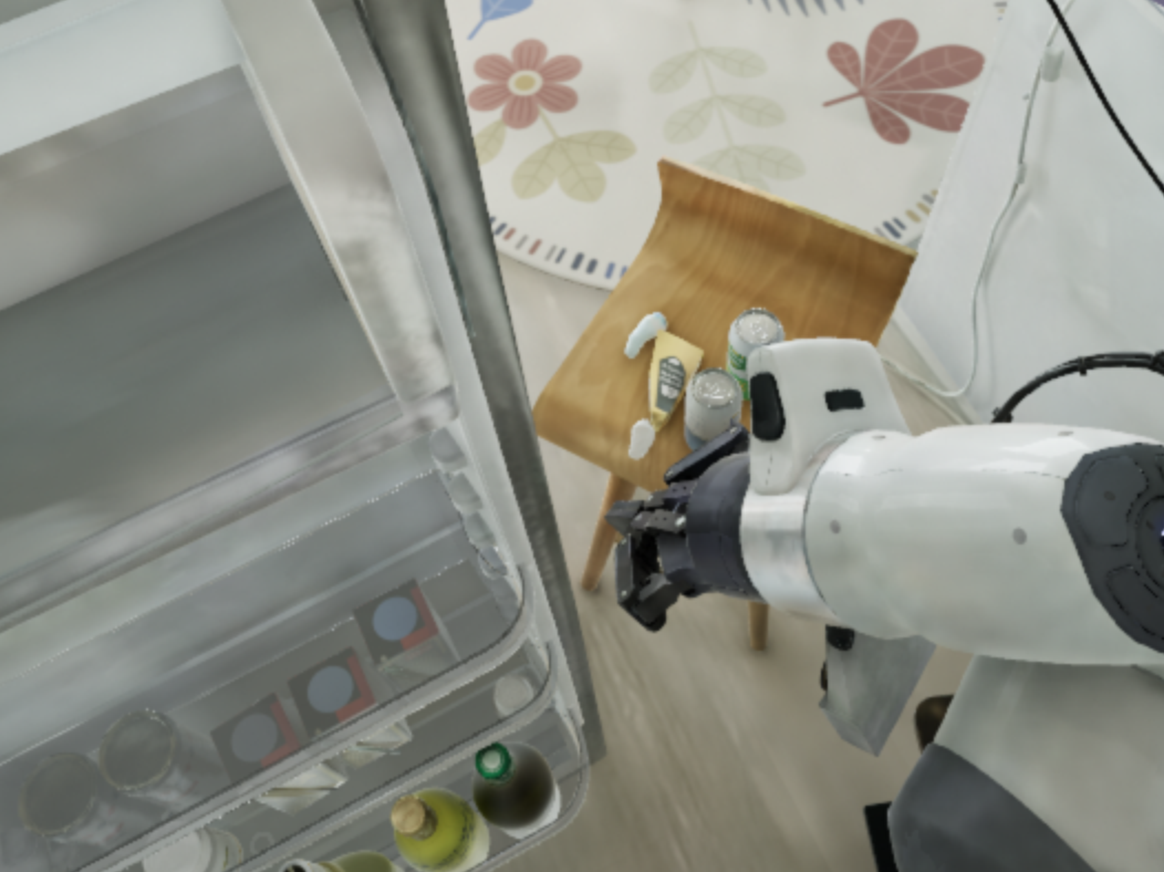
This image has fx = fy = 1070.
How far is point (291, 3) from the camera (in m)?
0.290
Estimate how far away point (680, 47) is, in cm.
247.7
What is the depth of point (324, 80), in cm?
28.7
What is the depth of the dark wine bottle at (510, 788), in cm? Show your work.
Real size ≈ 7.3 cm
Opposite edges: (476, 806), (550, 769)
Apparent size = sqrt((550 - 476)^2 + (806 - 769)^2) = 83 px
Depth = focal length * real size / apparent size = 1070 * 7.3 / 83 = 94.1 cm
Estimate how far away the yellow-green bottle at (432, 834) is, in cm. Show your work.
Real size ≈ 7.6 cm
Opposite edges: (400, 853), (473, 811)
Apparent size = sqrt((473 - 400)^2 + (853 - 811)^2) = 84 px
Depth = focal length * real size / apparent size = 1070 * 7.6 / 84 = 96.8 cm
